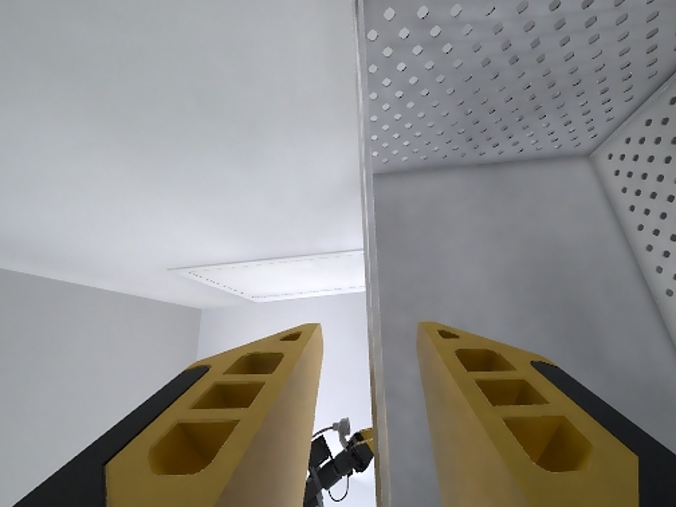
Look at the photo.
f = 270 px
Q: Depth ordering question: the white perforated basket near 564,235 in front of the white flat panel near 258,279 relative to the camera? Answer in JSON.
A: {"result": true}
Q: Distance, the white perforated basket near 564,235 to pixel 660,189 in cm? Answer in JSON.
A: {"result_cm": 9.4}
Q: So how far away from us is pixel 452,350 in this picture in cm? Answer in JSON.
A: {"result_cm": 6.4}
